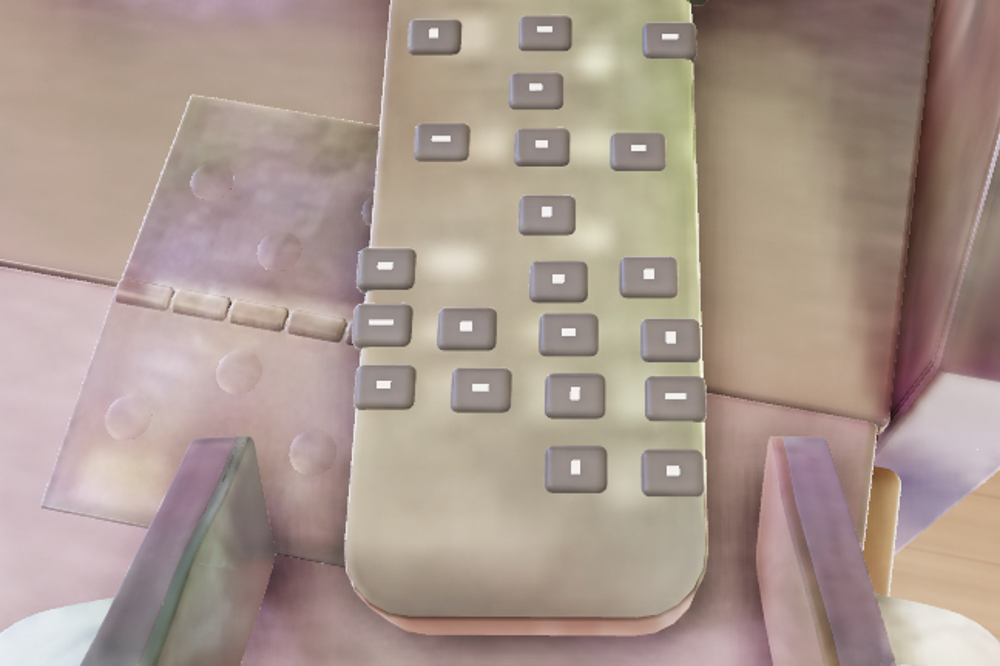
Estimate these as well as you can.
[request] Moving forward 1 cm along where it's aimed, does the hand stay short of the spot at pixel (980, 51)? Yes or no?
[reply] yes
[request] Looking down the gripper's axis, how far ahead of the tips is the spot at pixel (527, 80)?
[reply] about 3 cm
[request] Say the depth of the spot at pixel (99, 104).
[reply] about 17 cm
[request] For the spot at pixel (99, 104), what's the left/right correction for the gripper?
[reply] left by 6 cm
[request] Tell me whether the spot at pixel (980, 51) is left or right of the end effector.
[reply] right
